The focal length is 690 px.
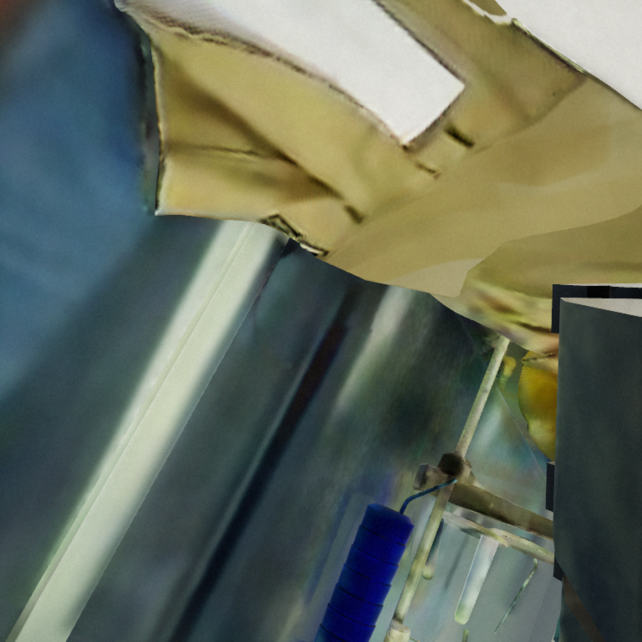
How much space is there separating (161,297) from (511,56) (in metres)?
0.325

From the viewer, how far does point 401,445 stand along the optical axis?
101.2 centimetres

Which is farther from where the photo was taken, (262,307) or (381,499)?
(381,499)

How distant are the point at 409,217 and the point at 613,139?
0.601ft

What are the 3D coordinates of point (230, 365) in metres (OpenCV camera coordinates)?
(-0.086, 0.042, 0.658)

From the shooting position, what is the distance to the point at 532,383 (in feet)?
2.937

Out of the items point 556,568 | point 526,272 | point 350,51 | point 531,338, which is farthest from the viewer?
point 531,338

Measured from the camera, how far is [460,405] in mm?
1166

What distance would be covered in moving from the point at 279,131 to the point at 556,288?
18.57 inches

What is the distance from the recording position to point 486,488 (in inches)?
54.52

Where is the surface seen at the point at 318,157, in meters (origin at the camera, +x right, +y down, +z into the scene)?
(-0.002, -0.128, 0.543)

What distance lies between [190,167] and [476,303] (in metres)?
0.397

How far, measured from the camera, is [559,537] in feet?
0.195

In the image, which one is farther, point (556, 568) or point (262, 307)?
point (262, 307)

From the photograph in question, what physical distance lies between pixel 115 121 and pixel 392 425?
60.5 centimetres

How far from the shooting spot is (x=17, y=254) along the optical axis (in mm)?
464

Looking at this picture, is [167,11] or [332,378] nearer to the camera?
[167,11]

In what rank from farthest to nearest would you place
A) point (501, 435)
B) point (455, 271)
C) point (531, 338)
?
point (501, 435)
point (531, 338)
point (455, 271)

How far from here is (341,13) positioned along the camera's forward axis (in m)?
0.473

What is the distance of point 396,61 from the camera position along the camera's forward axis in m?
0.496

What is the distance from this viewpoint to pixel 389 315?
89.1cm

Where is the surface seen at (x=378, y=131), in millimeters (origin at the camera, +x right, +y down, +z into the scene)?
(44, -144, 530)

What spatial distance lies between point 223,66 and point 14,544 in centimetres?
37.8
